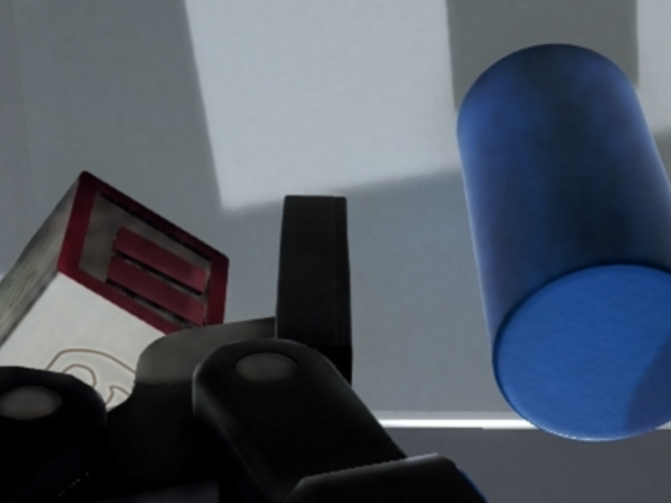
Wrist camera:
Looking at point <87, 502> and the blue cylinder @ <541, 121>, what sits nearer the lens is point <87, 502>.
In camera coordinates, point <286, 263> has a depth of 14.8 cm.
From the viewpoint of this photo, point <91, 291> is 22.9 cm away.
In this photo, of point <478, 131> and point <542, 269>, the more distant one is point <478, 131>.
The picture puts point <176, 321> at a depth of 23.9 cm.
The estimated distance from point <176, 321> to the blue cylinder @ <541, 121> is 6.4 cm.
